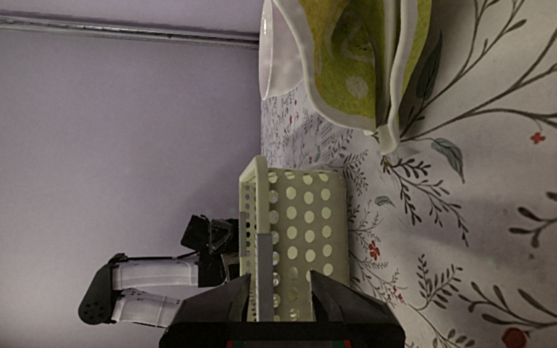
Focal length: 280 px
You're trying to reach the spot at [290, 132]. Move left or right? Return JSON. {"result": "right"}
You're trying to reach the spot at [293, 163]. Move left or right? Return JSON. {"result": "right"}
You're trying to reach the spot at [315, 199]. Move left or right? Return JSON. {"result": "right"}
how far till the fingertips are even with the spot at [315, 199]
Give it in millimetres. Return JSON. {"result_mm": 62}
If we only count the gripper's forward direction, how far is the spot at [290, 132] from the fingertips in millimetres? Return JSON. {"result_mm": 312}
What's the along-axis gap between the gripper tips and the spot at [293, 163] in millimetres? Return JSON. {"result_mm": 284}
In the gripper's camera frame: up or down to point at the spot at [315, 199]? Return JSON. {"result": "up"}
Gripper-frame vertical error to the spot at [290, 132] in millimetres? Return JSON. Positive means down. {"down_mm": -84}
